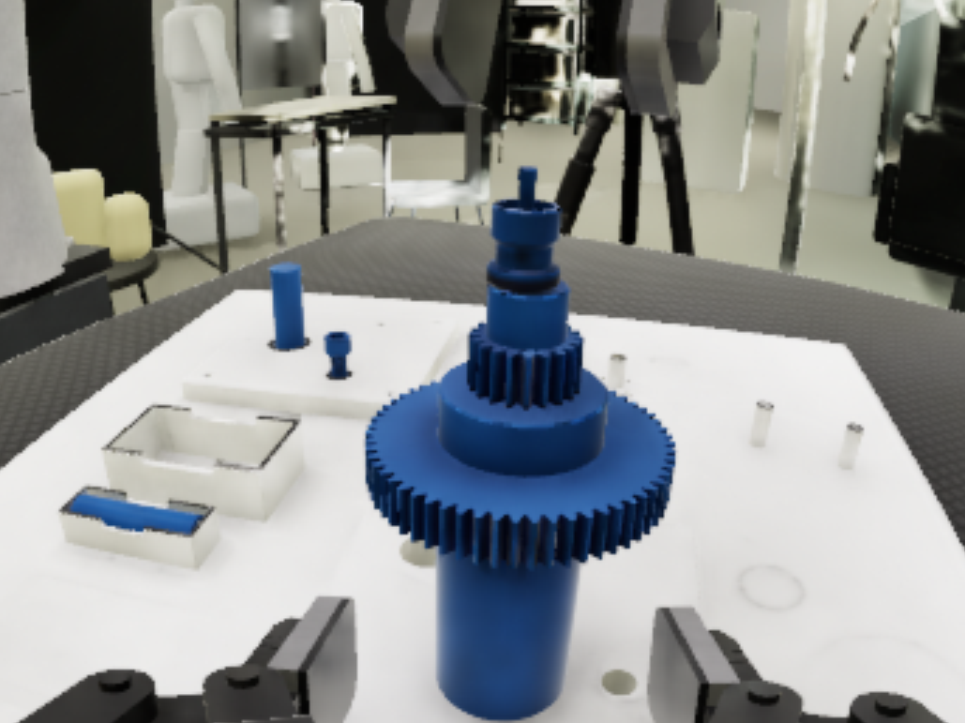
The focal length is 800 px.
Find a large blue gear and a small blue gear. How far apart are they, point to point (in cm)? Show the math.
Large blue gear: pixel (459, 493), depth: about 13.9 cm
Small blue gear: pixel (519, 350), depth: about 14.3 cm
Offset in the image plane: about 2.8 cm
Depth offset = 14.3 - 13.9 = 0.4 cm
Distance = sqrt(offset in the image plane^2 + depth offset^2) = sqrt(2.8^2 + 0.4^2) = 2.8 cm
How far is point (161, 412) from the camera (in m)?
0.306
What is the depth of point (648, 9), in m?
0.105
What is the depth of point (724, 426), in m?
0.342
